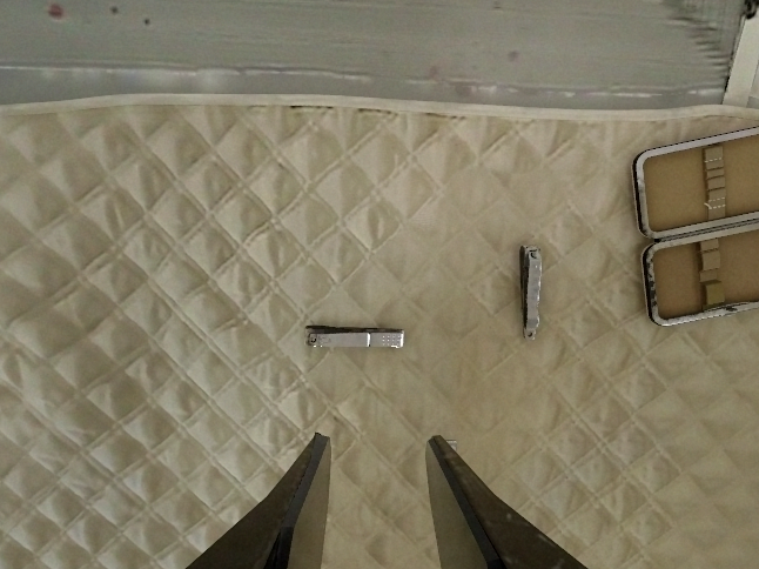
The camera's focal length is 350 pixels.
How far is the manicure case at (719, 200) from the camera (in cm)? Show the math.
Physical size ≈ 12.3 cm
Endpoints: (712, 136), (732, 314)
Size in pixels = √((732 - 712)² + (314 - 136)²) = 179 px
Distance from the camera = focal length × physical size / size in pixels = 350 × 12.3 / 179 = 24.1 cm
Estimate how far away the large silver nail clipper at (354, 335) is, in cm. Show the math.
Physical size ≈ 7.2 cm
Endpoints: (304, 335), (403, 335)
Size in pixels = 403 - 304 = 99 px
Distance from the camera = focal length × physical size / size in pixels = 350 × 7.2 / 99 = 25.5 cm
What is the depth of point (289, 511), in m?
0.070
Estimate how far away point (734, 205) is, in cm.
24.4
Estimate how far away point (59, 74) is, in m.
0.251
